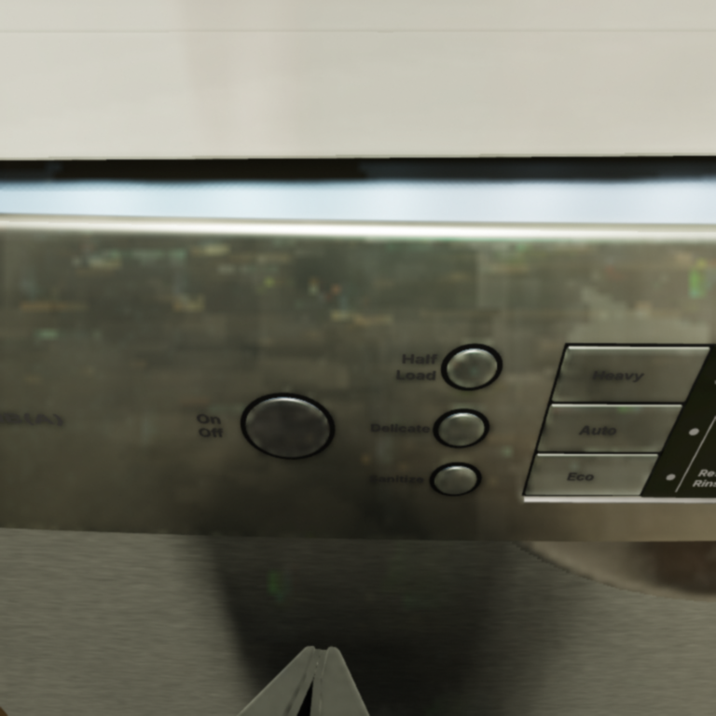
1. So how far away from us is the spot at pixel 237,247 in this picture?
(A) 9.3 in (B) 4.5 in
B
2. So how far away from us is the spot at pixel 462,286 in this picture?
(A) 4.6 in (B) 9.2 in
A
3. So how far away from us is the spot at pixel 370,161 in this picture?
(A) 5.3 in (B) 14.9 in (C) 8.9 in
A
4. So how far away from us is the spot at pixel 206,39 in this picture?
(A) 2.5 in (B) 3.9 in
B
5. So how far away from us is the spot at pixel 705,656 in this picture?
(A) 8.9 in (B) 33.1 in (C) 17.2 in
A
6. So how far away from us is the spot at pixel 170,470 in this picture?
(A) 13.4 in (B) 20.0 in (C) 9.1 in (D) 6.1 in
D
